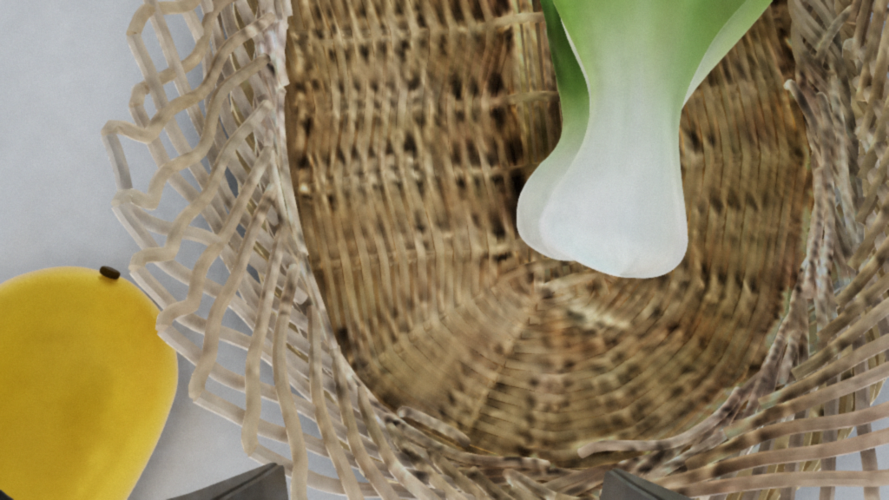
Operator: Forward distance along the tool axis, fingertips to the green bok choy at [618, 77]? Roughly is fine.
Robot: about 0.11 m
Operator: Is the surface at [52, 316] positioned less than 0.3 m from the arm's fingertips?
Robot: yes
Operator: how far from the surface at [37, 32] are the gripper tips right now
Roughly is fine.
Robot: about 0.23 m
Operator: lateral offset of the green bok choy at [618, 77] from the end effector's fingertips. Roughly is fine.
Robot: right: 0.05 m
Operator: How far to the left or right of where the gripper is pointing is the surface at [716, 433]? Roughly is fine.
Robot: right: 0.08 m
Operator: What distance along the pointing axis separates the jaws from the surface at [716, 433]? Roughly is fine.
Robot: about 0.06 m
